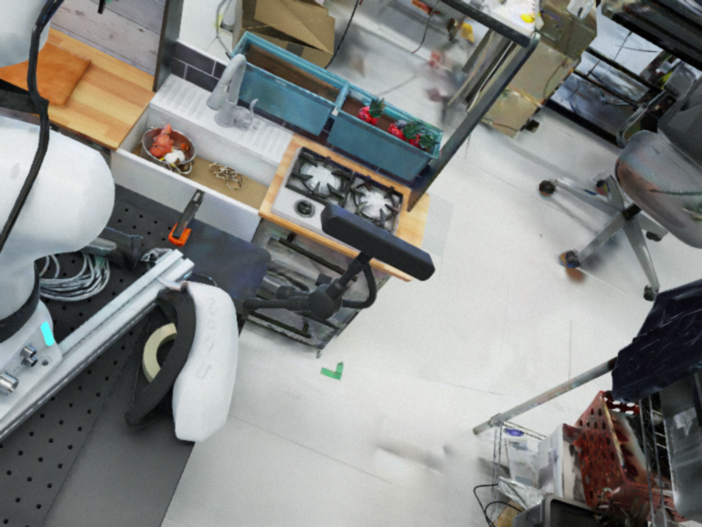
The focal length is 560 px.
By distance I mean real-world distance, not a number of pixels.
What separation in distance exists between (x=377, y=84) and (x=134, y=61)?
148.0cm

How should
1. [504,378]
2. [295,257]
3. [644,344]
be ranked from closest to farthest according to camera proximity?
1. [644,344]
2. [295,257]
3. [504,378]

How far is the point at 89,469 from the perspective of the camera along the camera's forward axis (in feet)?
2.46

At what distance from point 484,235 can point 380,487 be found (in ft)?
3.80

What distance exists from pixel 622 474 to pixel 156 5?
156.8cm

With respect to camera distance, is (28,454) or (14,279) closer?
(14,279)

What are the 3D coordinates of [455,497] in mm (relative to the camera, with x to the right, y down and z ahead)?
(318, 710, 1714)

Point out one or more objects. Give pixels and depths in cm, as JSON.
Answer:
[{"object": "teal planter box", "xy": [315, 102], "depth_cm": 128.4}, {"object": "grey faucet spout", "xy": [233, 66], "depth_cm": 115.3}, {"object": "pink red toy", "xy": [159, 148], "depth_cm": 133.6}, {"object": "red toy fruit", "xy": [374, 110], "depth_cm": 127.7}]

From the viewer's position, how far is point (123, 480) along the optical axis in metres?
0.76

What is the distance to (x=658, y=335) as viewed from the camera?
114.2cm

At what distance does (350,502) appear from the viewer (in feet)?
5.20

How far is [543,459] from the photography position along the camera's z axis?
1687mm

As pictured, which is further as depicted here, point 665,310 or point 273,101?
point 273,101

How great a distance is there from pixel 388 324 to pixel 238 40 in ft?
4.16

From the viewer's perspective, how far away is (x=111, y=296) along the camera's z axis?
0.87 m

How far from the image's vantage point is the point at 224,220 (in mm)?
1314

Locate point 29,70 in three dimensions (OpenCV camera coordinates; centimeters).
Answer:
(-24.4, -14.6, 42.8)

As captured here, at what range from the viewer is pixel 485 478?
70.33 inches
